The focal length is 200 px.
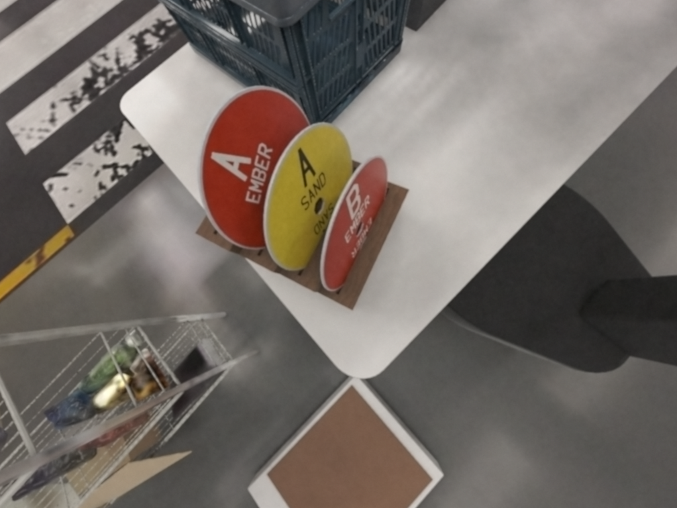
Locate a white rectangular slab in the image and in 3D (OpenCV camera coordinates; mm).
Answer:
[267,498], at (-280, 958, 785)

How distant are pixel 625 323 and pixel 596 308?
6.7cm

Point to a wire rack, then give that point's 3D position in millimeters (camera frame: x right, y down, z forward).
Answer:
[43,457], at (-469, 322, 314)

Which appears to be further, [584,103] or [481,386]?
[481,386]

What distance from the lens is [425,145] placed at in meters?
0.27

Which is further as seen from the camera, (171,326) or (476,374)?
(171,326)

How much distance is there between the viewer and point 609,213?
3.094 feet

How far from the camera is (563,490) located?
76.4 centimetres

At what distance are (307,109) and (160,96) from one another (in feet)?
0.96

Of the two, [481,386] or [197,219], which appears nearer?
[481,386]

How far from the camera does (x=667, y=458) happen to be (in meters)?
0.76

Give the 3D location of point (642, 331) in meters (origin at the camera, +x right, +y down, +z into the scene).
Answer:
(0.709, 0.181, 0.475)

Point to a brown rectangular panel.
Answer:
(345, 437)

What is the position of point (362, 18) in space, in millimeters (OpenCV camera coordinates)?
(26, -261, 220)

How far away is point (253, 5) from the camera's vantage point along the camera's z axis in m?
0.17

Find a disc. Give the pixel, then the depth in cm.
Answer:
[289, 245], 15.3 cm

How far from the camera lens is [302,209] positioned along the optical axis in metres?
0.15

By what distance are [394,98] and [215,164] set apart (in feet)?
0.95

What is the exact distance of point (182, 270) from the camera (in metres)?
1.08

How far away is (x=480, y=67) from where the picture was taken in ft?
0.94

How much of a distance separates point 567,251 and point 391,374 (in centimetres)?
76.7
